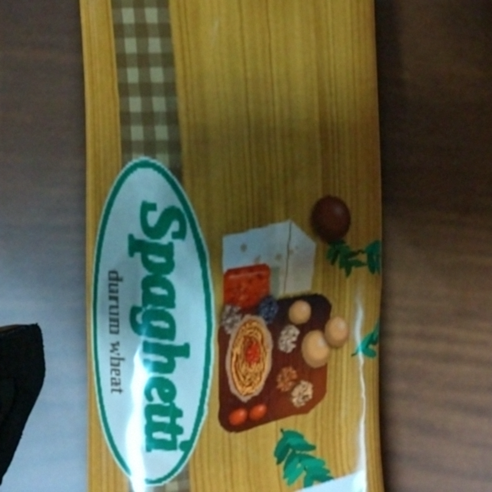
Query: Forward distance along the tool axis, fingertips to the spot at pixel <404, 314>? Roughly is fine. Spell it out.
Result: Five centimetres.
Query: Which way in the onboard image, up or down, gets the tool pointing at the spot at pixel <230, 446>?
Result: Down.
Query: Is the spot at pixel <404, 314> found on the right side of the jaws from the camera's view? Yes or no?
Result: Yes.
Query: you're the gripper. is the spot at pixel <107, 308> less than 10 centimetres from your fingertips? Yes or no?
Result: Yes.
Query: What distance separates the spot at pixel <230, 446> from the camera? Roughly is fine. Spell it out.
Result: Ten centimetres.
